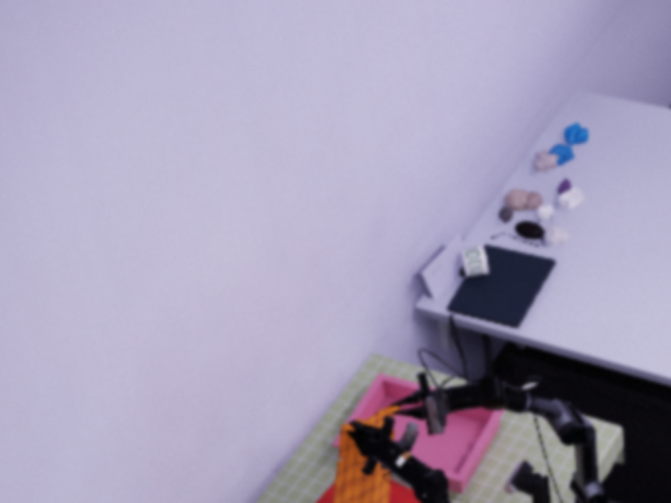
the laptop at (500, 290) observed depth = 482 cm
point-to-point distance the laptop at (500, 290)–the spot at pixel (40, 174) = 195 cm
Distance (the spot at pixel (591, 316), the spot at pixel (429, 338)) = 57 cm
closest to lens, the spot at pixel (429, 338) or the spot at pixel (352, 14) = the spot at pixel (352, 14)
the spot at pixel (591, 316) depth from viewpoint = 471 cm
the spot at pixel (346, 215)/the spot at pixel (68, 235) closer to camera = the spot at pixel (68, 235)
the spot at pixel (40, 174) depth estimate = 323 cm
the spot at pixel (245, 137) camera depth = 385 cm
